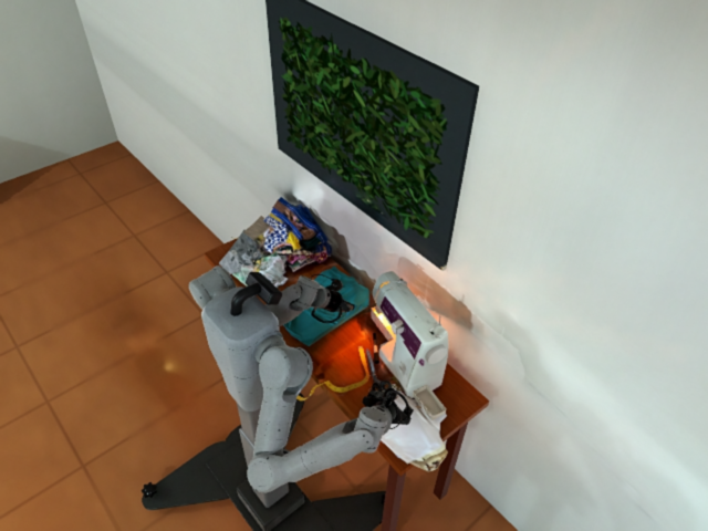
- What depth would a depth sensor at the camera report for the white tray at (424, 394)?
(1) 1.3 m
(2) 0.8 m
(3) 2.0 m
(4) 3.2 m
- 3
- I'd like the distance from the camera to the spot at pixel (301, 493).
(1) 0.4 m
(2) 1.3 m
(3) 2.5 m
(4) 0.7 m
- 3
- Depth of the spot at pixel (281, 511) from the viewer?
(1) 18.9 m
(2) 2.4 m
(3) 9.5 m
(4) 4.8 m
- 2
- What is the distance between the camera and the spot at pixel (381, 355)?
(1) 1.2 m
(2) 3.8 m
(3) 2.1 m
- 3
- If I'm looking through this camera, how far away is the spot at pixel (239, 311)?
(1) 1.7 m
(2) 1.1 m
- 1
